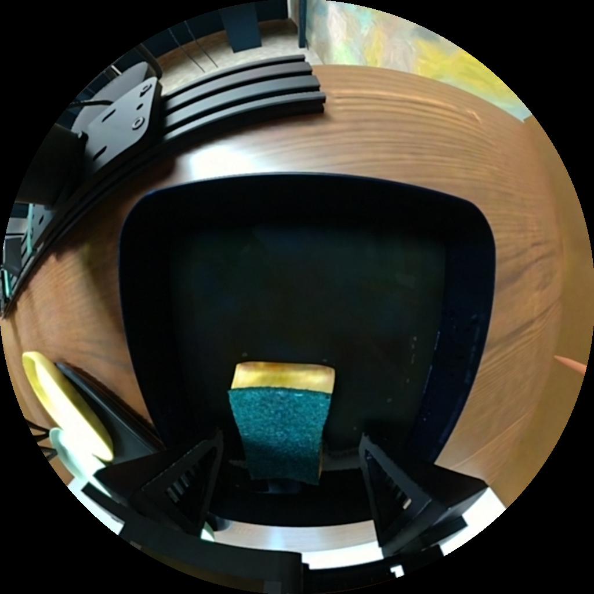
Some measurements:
Q: Compute the depth of the spot at pixel (x=231, y=142) in camera coordinates.
A. 17.5 centimeters B. 10.2 centimeters C. 52.0 centimeters D. 30.2 centimeters
A: B
Q: Which object lies further away from the lens, the spot at pixel (x=331, y=136) or the spot at pixel (x=136, y=242)?
A. the spot at pixel (x=331, y=136) B. the spot at pixel (x=136, y=242)
A: A
Q: What's the distance to the spot at pixel (x=158, y=473) from the camera position?
A. 5.9 centimeters B. 4.1 centimeters
A: B
Q: Tell me the distance between the camera and the spot at pixel (x=160, y=374).
A. 13.8 centimeters B. 9.5 centimeters
A: B
